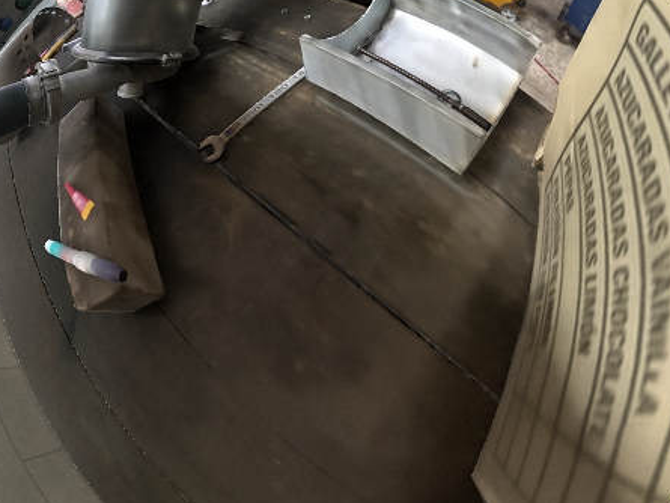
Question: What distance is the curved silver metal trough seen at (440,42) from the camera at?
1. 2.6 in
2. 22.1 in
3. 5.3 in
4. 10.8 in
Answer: 4.

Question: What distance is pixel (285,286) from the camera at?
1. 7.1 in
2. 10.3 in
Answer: 2.

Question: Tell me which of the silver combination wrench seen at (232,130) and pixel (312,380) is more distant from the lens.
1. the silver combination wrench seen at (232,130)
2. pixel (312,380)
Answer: 1.

